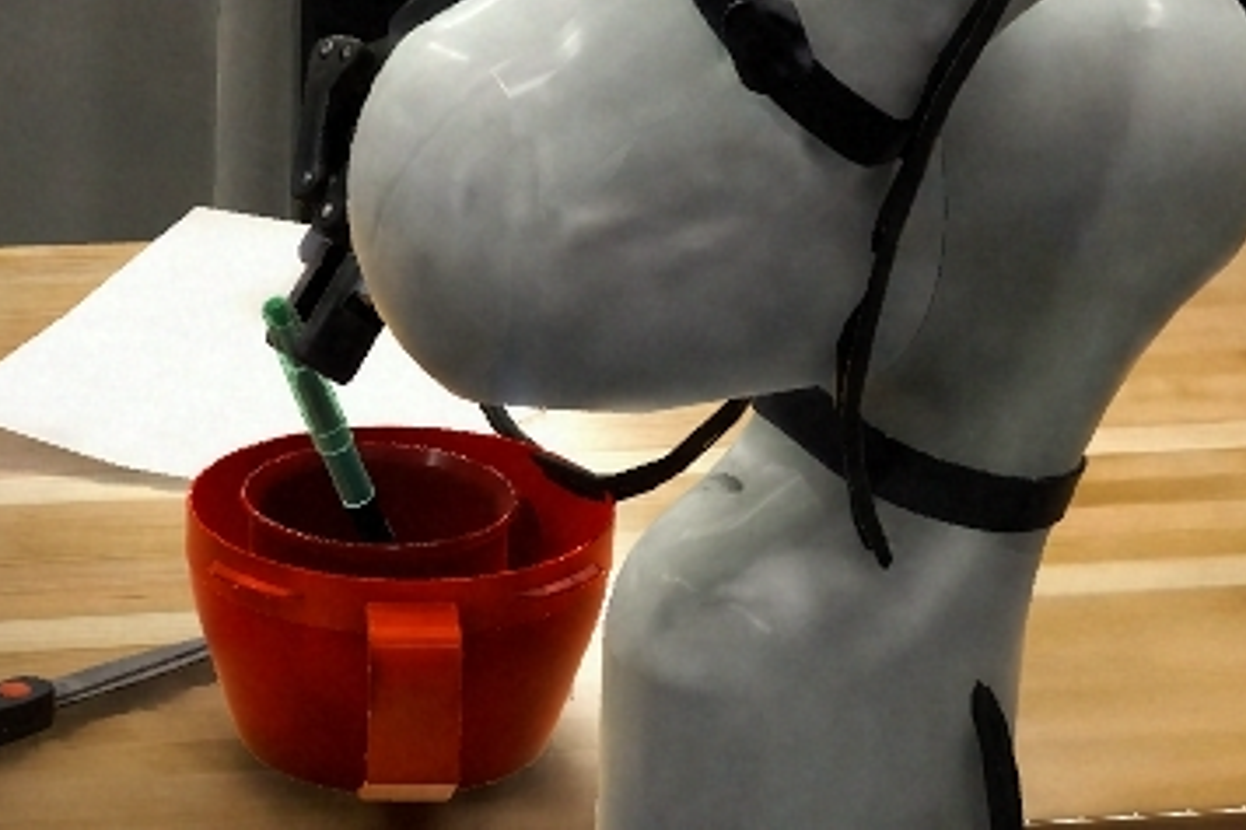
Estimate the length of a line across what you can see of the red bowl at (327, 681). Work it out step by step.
Actual size ≈ 12.7 cm
Edges: (196, 612), (602, 612)
Size in pixels = 602 - 196 = 406 px
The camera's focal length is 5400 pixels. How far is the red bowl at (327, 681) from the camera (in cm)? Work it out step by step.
Depth = focal length · actual size / size in pixels = 5400 · 12.7 / 406 = 168.9 cm
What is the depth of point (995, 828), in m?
1.38
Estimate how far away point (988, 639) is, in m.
1.38
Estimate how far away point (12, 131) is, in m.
3.02
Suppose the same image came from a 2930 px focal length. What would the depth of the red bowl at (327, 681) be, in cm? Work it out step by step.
Depth = focal length · actual size / size in pixels = 2930 · 12.7 / 406 = 91.7 cm
